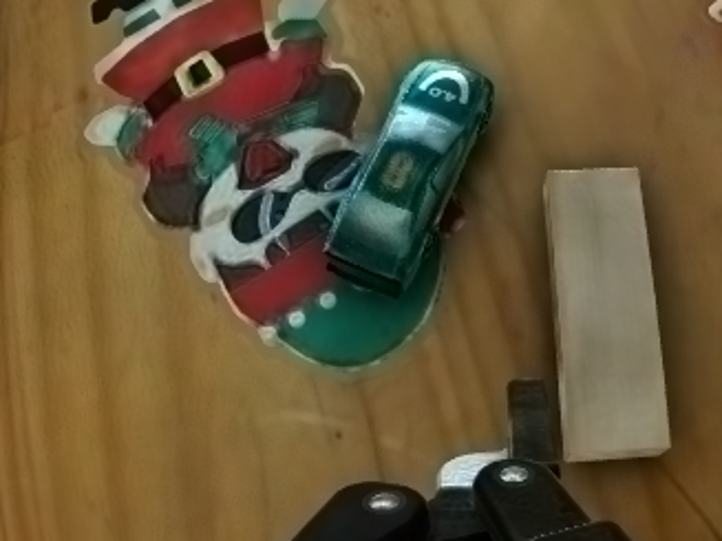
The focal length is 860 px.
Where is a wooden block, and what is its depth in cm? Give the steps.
Position in the image: (590, 213)
Opposite edges: (554, 317), (655, 309)
Span in the image = sqrt((655 - 554)^2 + (317 - 309)^2) = 101 px
True span: about 2.6 cm
Depth = focal length * true span / span in the image = 860 * 2.6 / 101 = 22.1 cm
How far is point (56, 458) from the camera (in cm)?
22.2
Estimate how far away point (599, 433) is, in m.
0.202
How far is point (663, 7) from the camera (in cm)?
26.3
